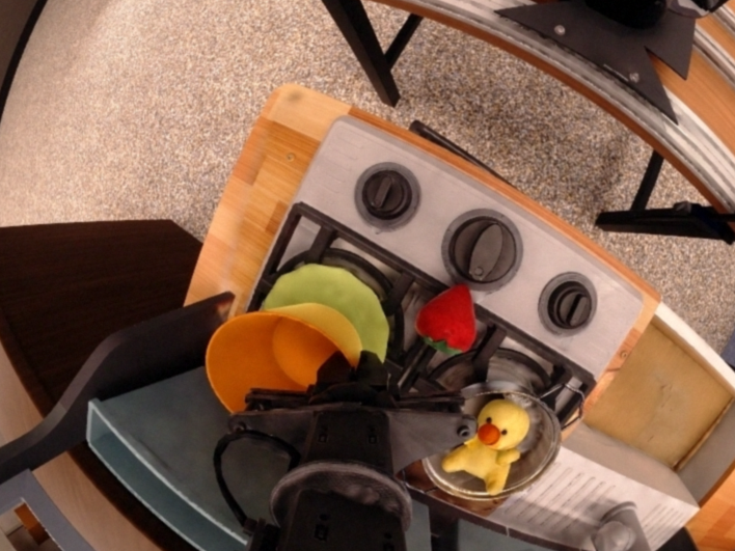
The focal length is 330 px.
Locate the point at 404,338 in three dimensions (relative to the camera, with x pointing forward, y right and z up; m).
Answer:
(0.247, 0.028, -0.048)

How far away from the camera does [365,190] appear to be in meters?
0.22

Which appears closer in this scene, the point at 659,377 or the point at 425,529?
the point at 425,529

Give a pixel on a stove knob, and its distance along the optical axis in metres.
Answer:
[574,308], 0.195 metres

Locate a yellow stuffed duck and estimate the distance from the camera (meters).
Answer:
(493,431), 0.186 meters

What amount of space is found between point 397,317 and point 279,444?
0.15m

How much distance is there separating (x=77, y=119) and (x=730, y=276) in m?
2.61

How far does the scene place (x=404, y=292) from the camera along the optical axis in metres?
0.22

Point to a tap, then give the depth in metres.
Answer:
(608, 541), 0.188 metres

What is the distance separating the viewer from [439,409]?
0.14 m

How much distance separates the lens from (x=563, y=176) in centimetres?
66.5

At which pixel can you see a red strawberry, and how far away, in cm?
(451,332), 18.9 cm

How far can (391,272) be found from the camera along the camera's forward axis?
0.795 feet

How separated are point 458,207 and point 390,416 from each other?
157 mm

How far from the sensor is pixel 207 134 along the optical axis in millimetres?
862

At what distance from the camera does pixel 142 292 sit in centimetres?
55.0

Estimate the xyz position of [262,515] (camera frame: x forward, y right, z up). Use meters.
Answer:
(0.153, -0.062, -0.140)

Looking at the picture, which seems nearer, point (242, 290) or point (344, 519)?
point (344, 519)

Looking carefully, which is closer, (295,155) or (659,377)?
(295,155)

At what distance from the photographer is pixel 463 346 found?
194 mm

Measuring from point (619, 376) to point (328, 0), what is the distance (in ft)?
1.93
